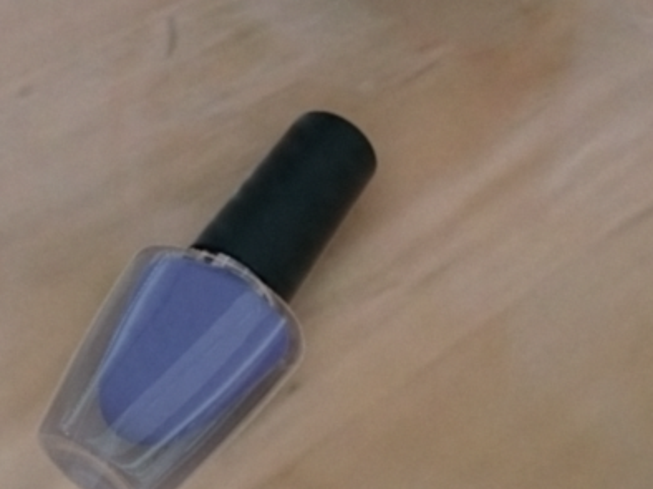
Planning a pinch grasp on the purple-blue nail polish located at [186, 357]: how wide is it (cm)? Spell it out. two centimetres
Whats the length of the purple-blue nail polish located at [186, 357]
Answer in cm. Spell it out. three centimetres
If I'm looking through this camera, how far away is the purple-blue nail polish located at [186, 357] (cm)? Spell it out. twelve centimetres
